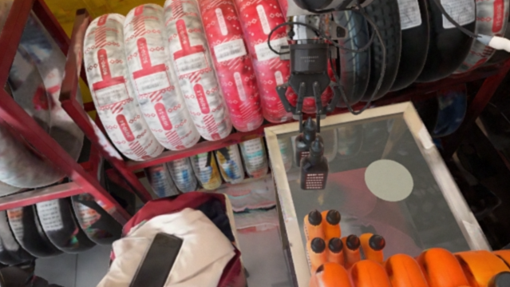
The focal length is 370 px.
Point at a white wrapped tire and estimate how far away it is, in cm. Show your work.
Position in the image: (152, 41)
Endpoints: (136, 7), (178, 150)
Size in the image = sqrt((178 - 136)^2 + (150 - 7)^2) = 149 px
Real size: about 46.3 cm
Depth = focal length * real size / size in the image = 370 * 46.3 / 149 = 115.0 cm
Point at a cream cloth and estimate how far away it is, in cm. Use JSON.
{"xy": [195, 269], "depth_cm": 91.6}
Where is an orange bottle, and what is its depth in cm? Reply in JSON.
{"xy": [314, 226], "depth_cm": 69.1}
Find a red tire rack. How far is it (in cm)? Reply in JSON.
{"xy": [75, 62], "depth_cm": 109.4}
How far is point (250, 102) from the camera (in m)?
1.075
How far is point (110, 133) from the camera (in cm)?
107.9
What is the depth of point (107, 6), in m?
1.469
